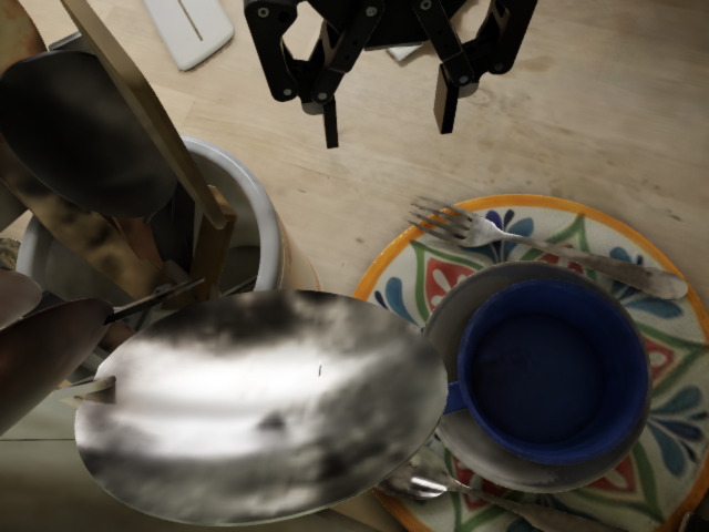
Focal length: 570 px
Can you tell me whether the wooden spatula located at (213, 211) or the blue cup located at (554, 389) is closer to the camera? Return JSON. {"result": "wooden spatula"}
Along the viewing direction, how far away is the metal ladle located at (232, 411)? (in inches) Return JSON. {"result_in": 6.2}
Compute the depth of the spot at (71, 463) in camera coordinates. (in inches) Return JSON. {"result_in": 11.8}
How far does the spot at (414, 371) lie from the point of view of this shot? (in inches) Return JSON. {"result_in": 5.9}
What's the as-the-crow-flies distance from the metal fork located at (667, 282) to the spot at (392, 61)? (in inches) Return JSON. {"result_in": 11.3}
